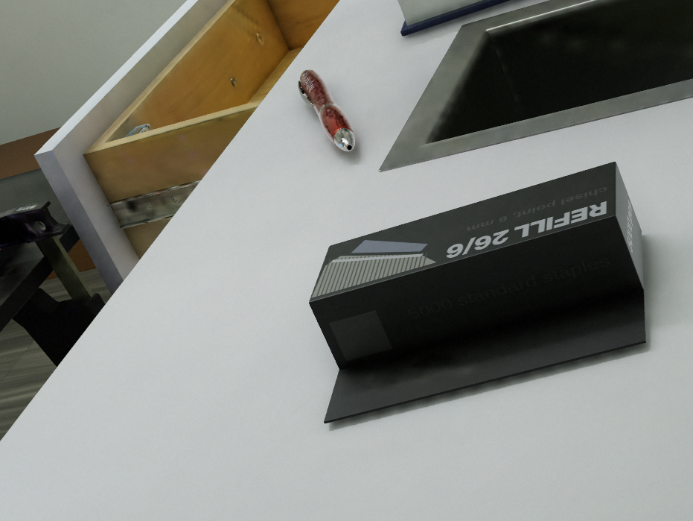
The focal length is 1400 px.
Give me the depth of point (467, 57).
The camera is 72.0 centimeters from point (467, 57).
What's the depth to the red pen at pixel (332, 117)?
Roughly 68.6 centimeters.
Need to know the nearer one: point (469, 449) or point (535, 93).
Pretty sure it's point (469, 449).
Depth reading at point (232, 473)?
46.7 centimeters.
